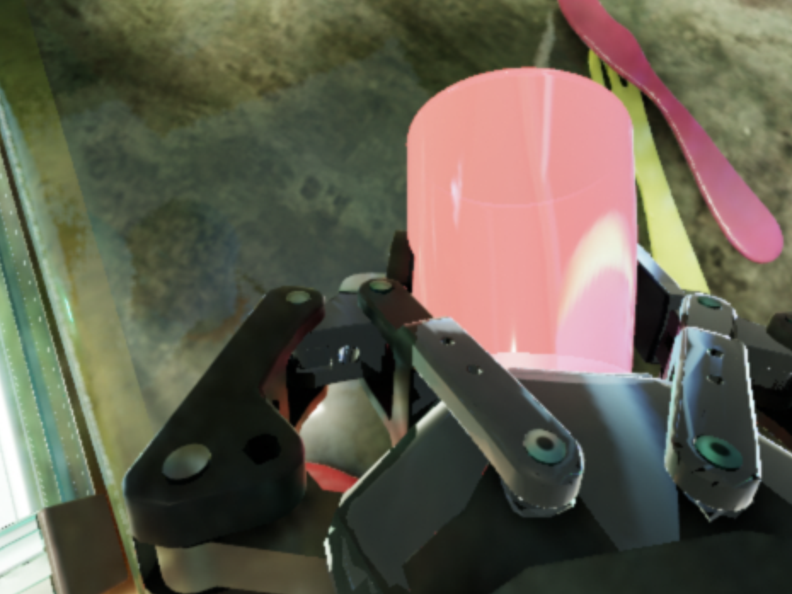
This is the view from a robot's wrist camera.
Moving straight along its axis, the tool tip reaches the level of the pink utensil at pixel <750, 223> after four centimetres.
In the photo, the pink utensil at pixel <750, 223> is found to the right of the gripper.
